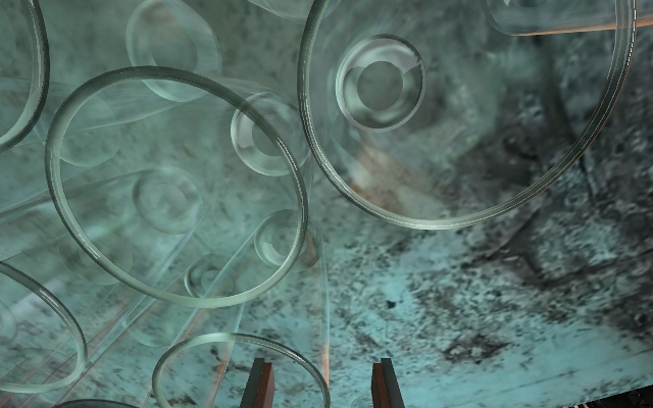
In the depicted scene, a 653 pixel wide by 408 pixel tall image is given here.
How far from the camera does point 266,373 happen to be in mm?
97

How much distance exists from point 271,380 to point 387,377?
4.2 cm

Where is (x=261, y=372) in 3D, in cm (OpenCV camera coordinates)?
(-2.3, 6.1, 9.7)

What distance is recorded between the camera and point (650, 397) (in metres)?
0.455

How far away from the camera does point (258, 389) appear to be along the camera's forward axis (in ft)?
0.302

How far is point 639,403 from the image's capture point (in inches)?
17.32

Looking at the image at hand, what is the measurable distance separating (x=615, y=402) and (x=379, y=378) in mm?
692

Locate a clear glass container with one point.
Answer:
[184,157]

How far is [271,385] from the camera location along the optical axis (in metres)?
0.100

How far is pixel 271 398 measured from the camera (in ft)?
0.330

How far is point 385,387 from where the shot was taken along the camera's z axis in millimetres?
93

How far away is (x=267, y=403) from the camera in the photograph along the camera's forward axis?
9.3 cm

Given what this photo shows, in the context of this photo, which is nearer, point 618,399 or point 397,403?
point 397,403

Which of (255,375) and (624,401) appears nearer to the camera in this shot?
(255,375)

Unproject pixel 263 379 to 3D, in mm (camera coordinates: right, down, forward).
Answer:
(-22, 62, 95)
